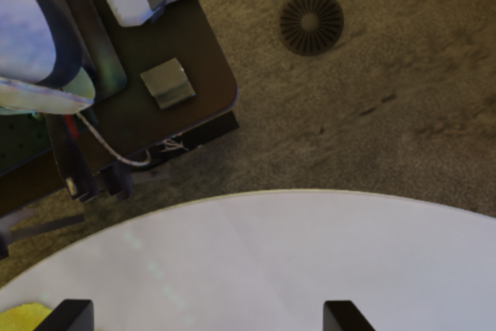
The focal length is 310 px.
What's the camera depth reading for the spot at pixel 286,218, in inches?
around 14.7 in
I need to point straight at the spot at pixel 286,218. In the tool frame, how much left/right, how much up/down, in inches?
right by 3.0 in, down by 1.2 in
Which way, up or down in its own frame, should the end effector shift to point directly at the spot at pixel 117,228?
down
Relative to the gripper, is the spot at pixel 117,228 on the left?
yes
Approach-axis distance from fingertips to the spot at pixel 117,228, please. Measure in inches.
around 12.0 in
